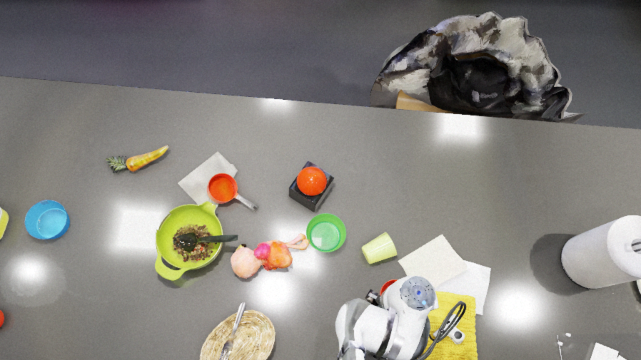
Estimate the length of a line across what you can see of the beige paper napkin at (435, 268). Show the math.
True size ~ 12.3 cm
Opposite edges: (421, 246), (443, 281)
Apparent size = sqrt((443 - 421)**2 + (281 - 246)**2) = 41 px
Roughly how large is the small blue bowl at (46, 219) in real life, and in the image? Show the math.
True size ~ 12.4 cm
Opposite edges: (24, 219), (69, 219)
Apparent size = 69 - 24 = 45 px
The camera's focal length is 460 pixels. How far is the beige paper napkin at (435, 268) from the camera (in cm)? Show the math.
Distance = focal length * true size / apparent size = 460 * 12.3 / 41 = 138.0 cm
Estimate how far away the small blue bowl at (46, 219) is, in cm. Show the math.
Distance = focal length * true size / apparent size = 460 * 12.4 / 45 = 126.8 cm
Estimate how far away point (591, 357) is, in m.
1.329
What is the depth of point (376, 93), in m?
1.735
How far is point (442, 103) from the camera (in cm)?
170.4
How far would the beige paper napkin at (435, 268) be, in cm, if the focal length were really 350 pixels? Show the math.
Distance = focal length * true size / apparent size = 350 * 12.3 / 41 = 105.0 cm
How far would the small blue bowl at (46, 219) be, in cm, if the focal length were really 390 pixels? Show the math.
Distance = focal length * true size / apparent size = 390 * 12.4 / 45 = 107.5 cm
